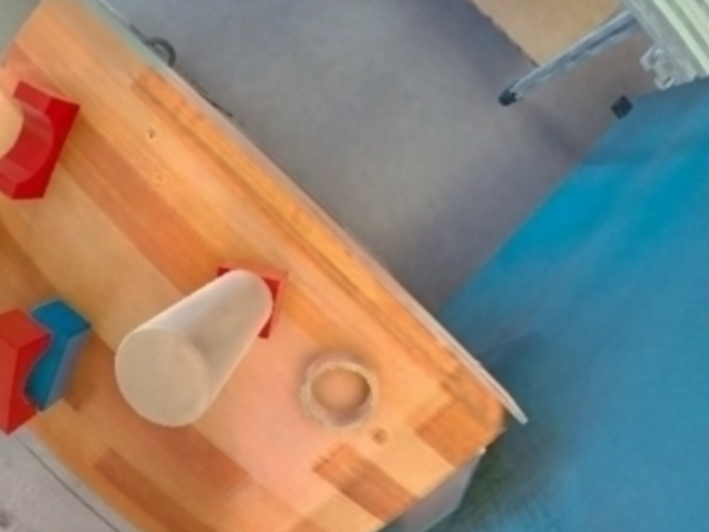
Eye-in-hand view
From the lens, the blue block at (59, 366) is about 203 millimetres away.
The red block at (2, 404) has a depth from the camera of 172 millimetres.
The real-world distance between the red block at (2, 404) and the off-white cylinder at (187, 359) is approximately 167 millimetres.
